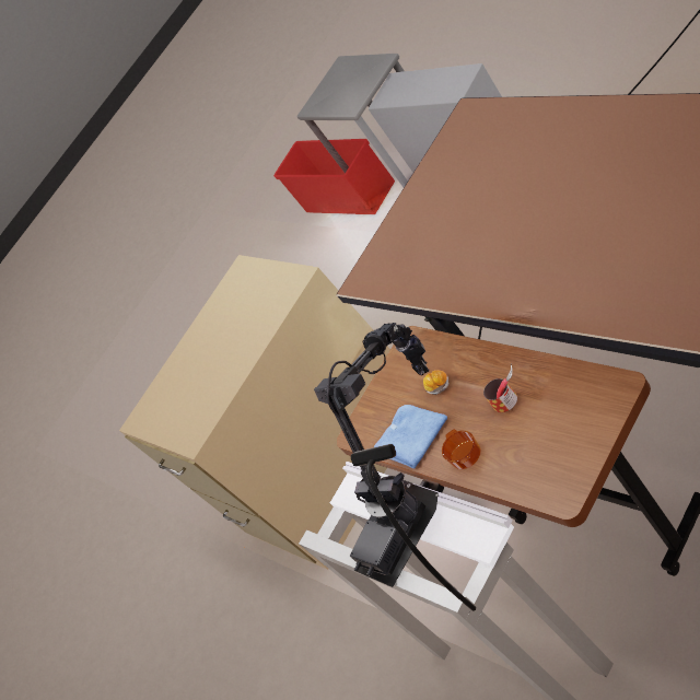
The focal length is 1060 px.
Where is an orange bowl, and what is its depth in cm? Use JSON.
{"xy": [457, 444], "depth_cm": 251.1}
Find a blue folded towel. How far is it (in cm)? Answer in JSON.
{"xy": [408, 419], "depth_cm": 263.2}
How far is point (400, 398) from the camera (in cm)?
270.9
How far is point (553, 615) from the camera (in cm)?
252.6
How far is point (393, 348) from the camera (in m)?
2.83
